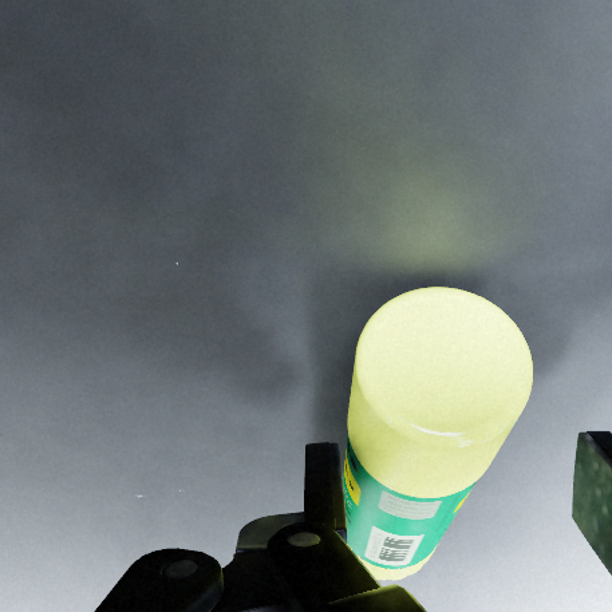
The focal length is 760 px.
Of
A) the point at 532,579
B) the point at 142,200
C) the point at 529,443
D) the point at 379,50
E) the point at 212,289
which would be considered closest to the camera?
the point at 379,50

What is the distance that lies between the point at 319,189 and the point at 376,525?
0.294ft

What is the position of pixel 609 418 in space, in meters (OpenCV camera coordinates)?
(0.081, 0.030, 0.199)

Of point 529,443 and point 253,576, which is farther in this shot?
point 529,443

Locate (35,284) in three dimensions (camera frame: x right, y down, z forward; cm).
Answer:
(-4.6, -0.4, 13.2)

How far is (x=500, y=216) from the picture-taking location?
0.400ft

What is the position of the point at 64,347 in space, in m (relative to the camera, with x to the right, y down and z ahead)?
(-0.047, 0.008, 0.151)

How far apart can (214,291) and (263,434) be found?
0.069 meters

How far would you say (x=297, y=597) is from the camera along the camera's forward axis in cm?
10.3

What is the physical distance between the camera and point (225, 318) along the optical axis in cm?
14.5

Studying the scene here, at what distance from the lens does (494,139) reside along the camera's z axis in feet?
0.351

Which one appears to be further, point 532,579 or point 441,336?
point 532,579

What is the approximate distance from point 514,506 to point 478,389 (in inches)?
6.32

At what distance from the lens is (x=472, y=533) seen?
0.296m

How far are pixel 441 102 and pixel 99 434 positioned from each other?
127 mm

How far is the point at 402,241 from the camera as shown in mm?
127

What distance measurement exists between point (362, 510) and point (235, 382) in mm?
41

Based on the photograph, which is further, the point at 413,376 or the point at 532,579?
the point at 532,579

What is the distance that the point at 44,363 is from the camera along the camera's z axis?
0.513 feet

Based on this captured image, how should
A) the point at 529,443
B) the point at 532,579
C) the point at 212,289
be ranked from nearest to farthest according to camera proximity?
1. the point at 212,289
2. the point at 529,443
3. the point at 532,579

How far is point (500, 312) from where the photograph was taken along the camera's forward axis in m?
0.131

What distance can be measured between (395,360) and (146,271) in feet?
0.147

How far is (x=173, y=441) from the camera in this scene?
0.196 metres
